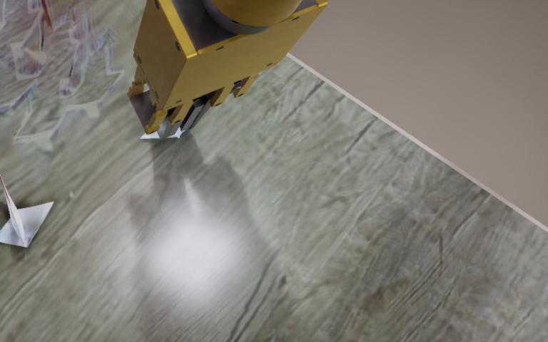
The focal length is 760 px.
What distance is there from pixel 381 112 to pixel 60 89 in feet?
3.340

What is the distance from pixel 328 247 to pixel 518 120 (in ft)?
3.692

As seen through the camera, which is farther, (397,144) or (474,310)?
(397,144)

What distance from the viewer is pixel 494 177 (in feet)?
4.944

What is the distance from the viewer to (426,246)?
1.914ft

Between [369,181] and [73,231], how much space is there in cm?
23.3

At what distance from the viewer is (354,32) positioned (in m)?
1.658

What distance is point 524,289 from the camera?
1.882 feet

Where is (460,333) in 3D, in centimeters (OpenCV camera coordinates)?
(13.6, 11.9, 55.1)

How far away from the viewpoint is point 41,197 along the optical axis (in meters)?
0.570

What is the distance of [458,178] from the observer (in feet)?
2.025

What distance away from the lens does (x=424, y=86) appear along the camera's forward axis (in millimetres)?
1603

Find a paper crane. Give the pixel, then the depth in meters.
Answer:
(23, 227), 0.555 meters

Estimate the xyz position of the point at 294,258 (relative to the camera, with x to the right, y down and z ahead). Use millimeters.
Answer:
(15, 65, 567)

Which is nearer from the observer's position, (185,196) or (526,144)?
(185,196)

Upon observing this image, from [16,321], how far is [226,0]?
30.2 centimetres

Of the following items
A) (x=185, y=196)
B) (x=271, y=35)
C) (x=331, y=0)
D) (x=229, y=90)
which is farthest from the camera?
(x=331, y=0)

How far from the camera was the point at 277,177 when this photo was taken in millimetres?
600
